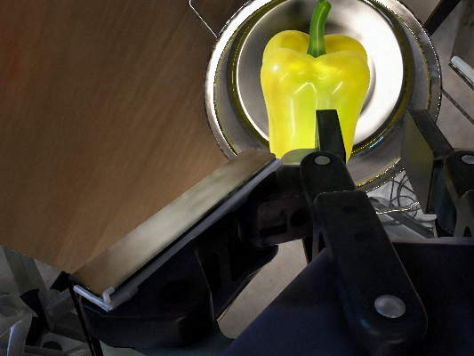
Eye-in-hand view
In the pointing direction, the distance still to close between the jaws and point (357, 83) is 1.1 centimeters.
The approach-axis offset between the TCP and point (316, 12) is 2.8 centimeters.
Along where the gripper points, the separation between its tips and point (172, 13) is 5.9 centimeters.
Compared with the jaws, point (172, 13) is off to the left.
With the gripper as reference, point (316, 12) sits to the left.
